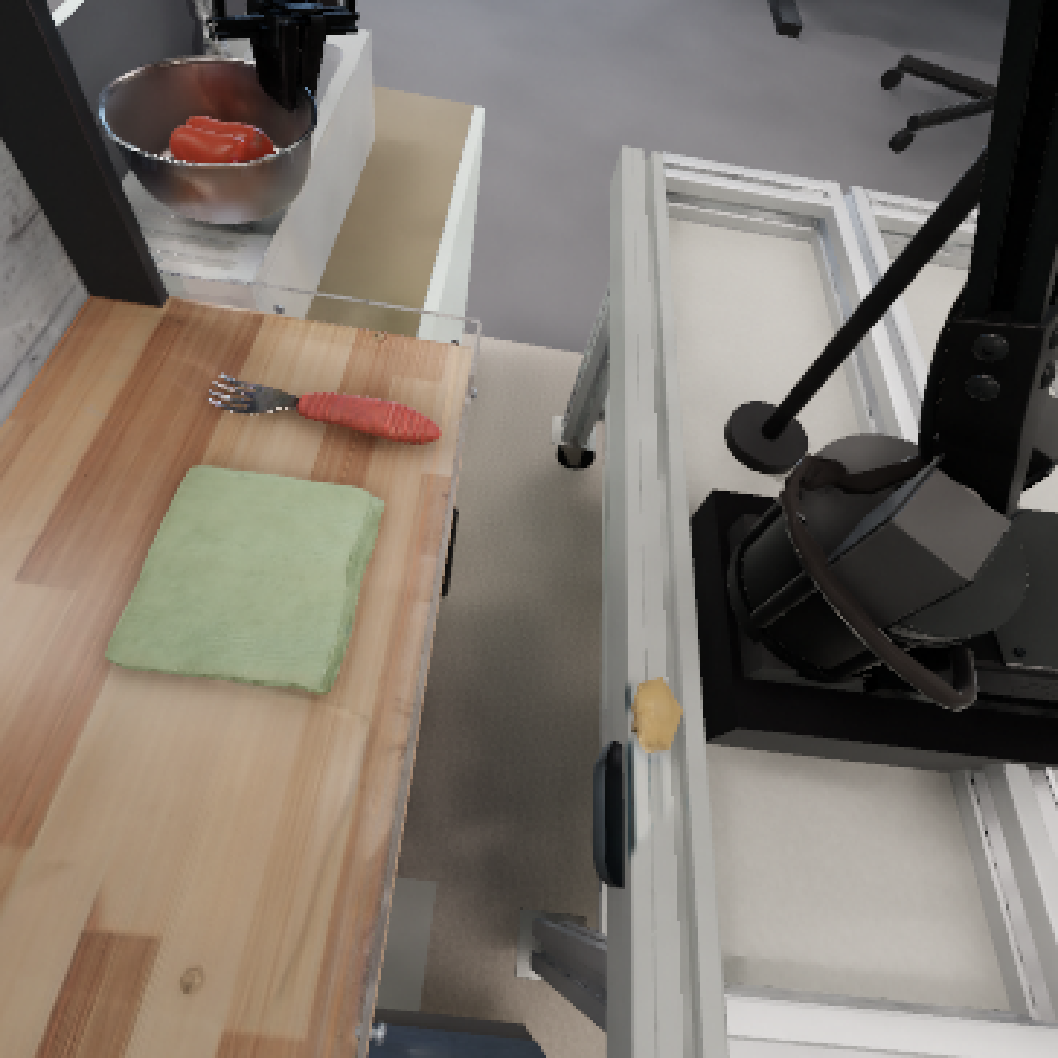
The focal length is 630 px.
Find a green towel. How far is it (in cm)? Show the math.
Pixel: (263, 594)
Opposite edges: (145, 562), (357, 596)
Span in the image = √((357 − 145)² + (596 − 562)²) = 215 px
Actual span ≈ 10.2 cm
Depth = focal length × actual span ÷ span in the image = 630 × 10.2 ÷ 215 = 29.9 cm
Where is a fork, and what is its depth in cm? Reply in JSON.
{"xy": [393, 425], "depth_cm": 35.6}
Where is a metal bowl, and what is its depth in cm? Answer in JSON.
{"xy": [204, 79], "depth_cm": 39.4}
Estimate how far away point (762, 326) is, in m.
0.54
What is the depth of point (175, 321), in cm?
39.2
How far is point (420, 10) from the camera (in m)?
1.74
